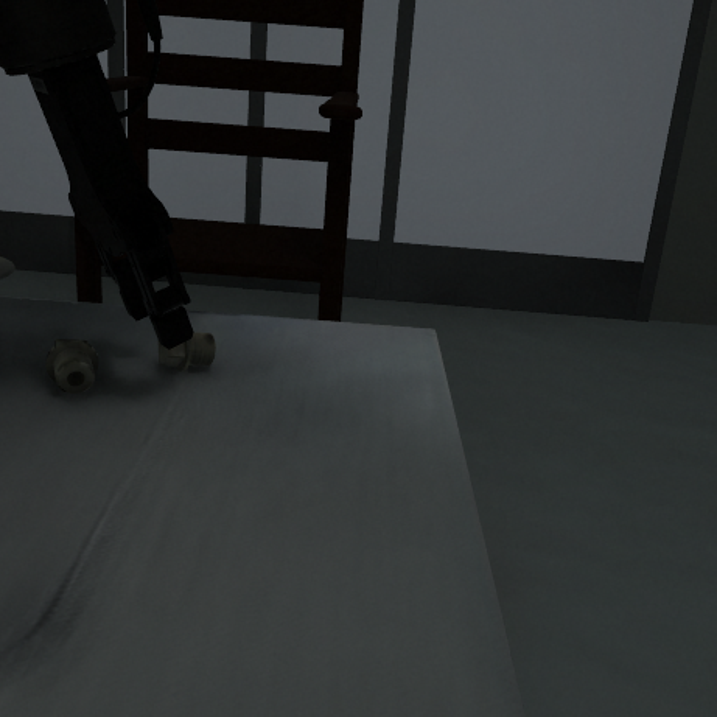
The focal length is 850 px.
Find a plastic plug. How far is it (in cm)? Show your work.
Location: (78, 377)
Opposite edges: (71, 339), (71, 393)
Size in the image = 393 - 339 = 54 px
True size: about 2.9 cm
Distance = focal length * true size / size in the image = 850 * 2.9 / 54 = 45.6 cm
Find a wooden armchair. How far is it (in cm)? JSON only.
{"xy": [302, 252], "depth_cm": 182.9}
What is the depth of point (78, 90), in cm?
39.9
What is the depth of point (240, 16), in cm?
192.5
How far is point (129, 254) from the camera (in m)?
0.42
